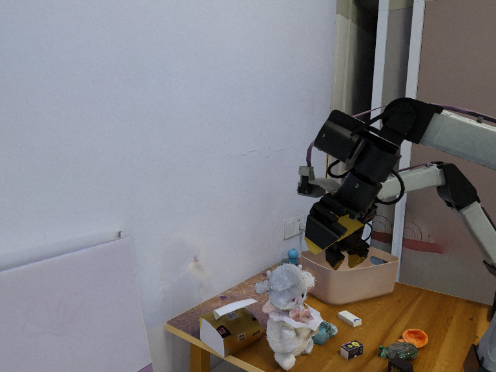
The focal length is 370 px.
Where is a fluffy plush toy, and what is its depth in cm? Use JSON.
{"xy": [291, 318], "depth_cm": 77.1}
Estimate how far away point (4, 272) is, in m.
0.609
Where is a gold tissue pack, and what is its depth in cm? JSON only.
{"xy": [222, 331], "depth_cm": 83.3}
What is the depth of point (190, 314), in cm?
102.0
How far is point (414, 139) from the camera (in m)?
0.537
